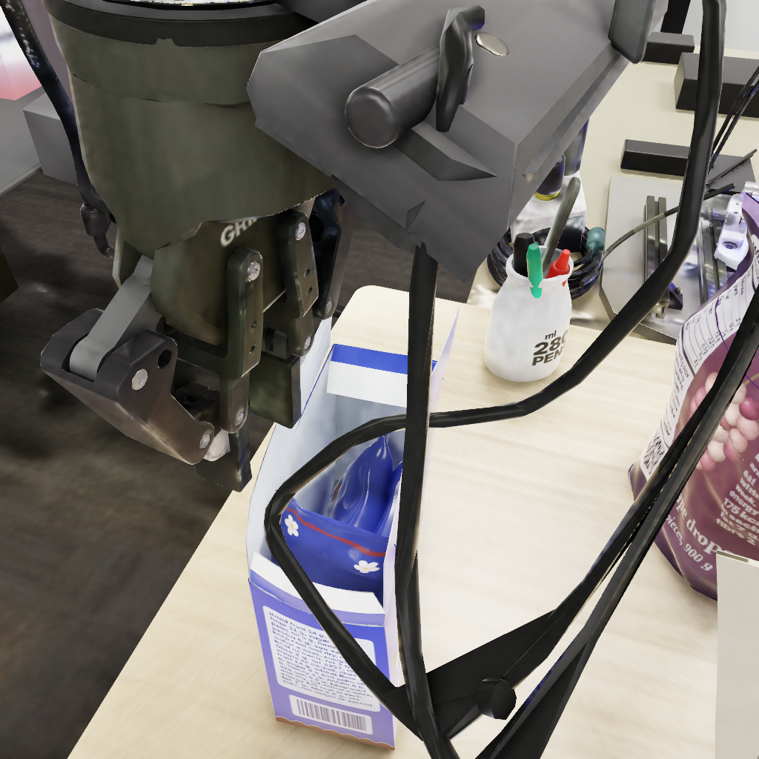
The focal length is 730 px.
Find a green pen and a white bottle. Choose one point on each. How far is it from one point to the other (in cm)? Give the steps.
Green pen: pixel (534, 279), depth ≈ 54.1 cm
White bottle: pixel (531, 356), depth ≈ 58.5 cm
Offset in the image plane ≈ 5.6 cm
Depth offset = 58.5 - 54.1 = 4.4 cm
Distance = √(offset in the image plane² + depth offset²) = √(5.6² + 4.4²) = 7.1 cm
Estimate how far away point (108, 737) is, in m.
0.400
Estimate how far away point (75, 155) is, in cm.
144.7
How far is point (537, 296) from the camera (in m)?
0.555
